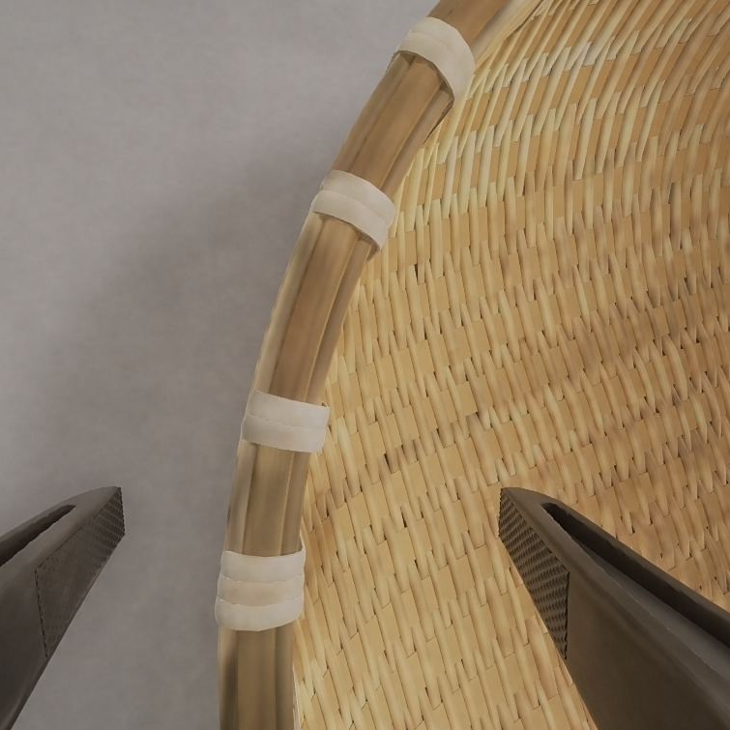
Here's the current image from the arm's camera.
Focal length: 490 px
How far does the camera sit from the surface at x=380, y=585? Round it. Tell me briefly. It's roughly 14 cm from the lens.
Could you work out the distance between the surface at x=209, y=298 and the surface at x=162, y=434? Round it. Tell me briefly. Best guess: 4 cm.
Quick one: depth of the surface at x=263, y=164? Round it. Tell me briefly. Estimated at 15 cm.
The surface at x=162, y=434 and the surface at x=379, y=178: which one is nearer to the camera? Tell me briefly. The nearer one is the surface at x=379, y=178.
How far from the camera would you say the surface at x=604, y=588 is? Round it. Tell me briefly. It's roughly 6 cm from the lens.
Tell me how far into the scene the surface at x=578, y=608 sits, measured from the camera. Round it. Tell me briefly. That's 7 cm.
